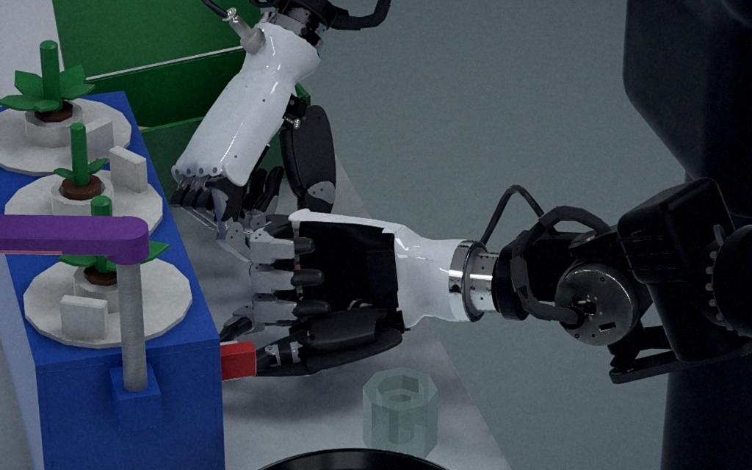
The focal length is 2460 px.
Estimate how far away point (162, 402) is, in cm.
152.3
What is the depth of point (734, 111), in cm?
163.0
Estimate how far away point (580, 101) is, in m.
3.57
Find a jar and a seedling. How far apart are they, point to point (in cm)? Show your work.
Jar: pixel (386, 393), depth ≈ 162.5 cm
Seedling: pixel (79, 181), depth ≈ 161.2 cm
Offset across the image ≈ 24.5 cm
Depth offset = 162.5 - 161.2 = 1.3 cm
Total distance = sqrt(offset across the image^2 + depth offset^2) = sqrt(24.5^2 + 1.3^2) = 24.5 cm
